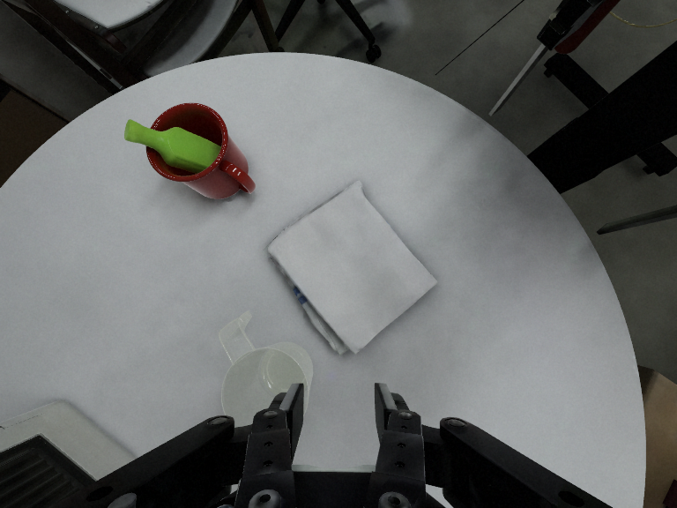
Input: Find the depth of the green toy. (in cm) Answer in a sentence.
Output: I'd estimate 30.0cm.
Input: Lateral shift needed to align the end effector with the green toy? (in cm) Answer in a sentence.
Output: It comes to 17.4cm left.
Input: Which is closer to the gripper's fingertips, pixel (436, 343) or pixel (395, 210)? Answer in a sentence.
Output: It's pixel (436, 343).
